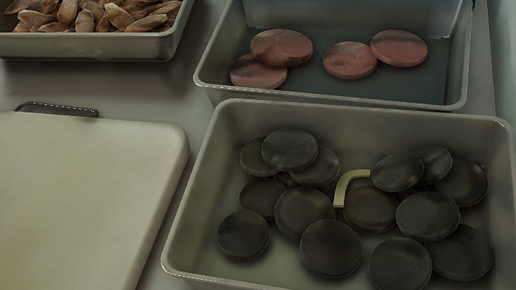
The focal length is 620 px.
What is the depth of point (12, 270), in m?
0.516
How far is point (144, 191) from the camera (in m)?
0.560
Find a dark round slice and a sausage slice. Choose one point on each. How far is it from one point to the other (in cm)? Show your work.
Dark round slice: pixel (260, 167), depth ≈ 56.2 cm
Sausage slice: pixel (298, 50), depth ≈ 69.0 cm
Difference in the image plane ≈ 13.2 cm
Depth difference = 69.0 - 56.2 = 12.8 cm
Total distance = √(difference in the image plane² + depth difference²) = √(13.2² + 12.8²) = 18.4 cm
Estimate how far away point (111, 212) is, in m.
0.547
